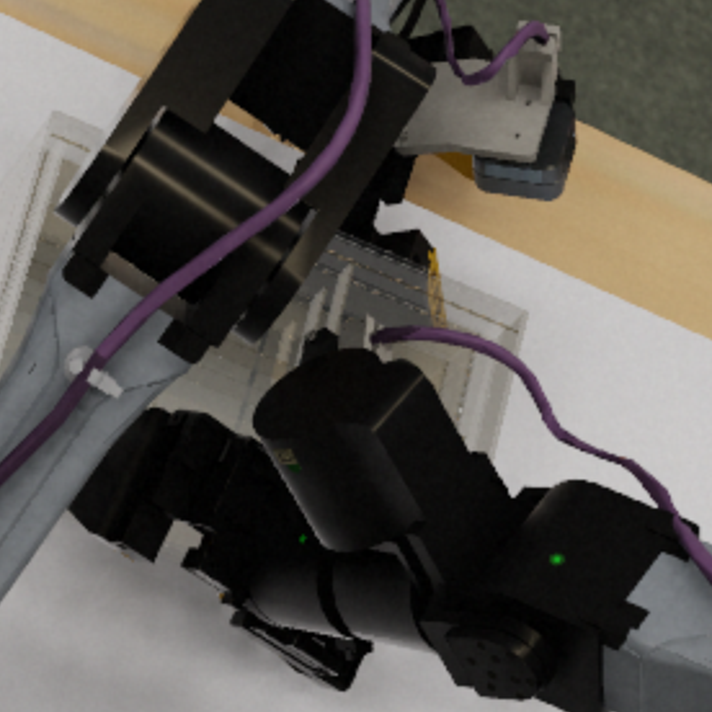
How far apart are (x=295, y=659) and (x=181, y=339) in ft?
0.779

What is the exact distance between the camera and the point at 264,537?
5.248 ft

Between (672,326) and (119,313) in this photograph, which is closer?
(119,313)

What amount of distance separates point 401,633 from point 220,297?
176 millimetres

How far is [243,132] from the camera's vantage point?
6.082 ft

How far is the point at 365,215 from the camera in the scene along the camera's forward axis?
1775 millimetres

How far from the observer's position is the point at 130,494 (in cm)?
160.8

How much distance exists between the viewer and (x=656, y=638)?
4.784ft

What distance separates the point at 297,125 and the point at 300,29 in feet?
0.124

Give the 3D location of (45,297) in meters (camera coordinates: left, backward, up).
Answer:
(0.116, -1.458, 0.022)

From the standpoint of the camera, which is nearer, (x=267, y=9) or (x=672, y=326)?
(x=267, y=9)

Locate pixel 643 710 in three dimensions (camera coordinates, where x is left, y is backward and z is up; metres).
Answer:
(-0.110, -1.482, -0.136)

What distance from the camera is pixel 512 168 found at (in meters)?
1.755

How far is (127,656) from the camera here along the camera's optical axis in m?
1.721

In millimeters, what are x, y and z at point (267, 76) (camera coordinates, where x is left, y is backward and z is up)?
(34, -1487, 107)

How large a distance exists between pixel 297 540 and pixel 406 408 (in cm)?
11.5

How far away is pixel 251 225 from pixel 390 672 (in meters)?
0.399

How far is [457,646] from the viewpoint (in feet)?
4.896

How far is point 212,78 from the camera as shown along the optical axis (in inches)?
56.89

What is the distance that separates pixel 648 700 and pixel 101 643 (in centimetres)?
32.9
